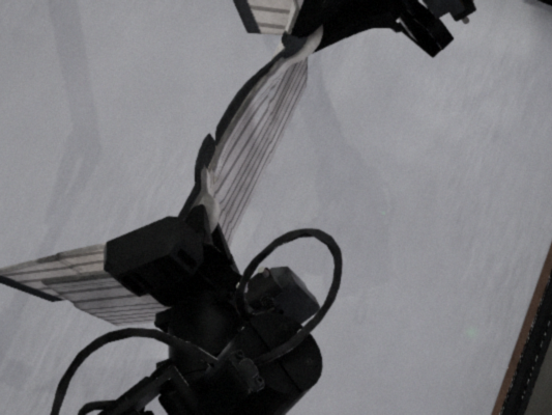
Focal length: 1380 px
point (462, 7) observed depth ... 1.04 meters.
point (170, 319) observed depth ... 0.96 meters.
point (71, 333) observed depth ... 1.32 meters.
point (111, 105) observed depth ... 1.41 meters.
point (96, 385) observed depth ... 1.31 meters.
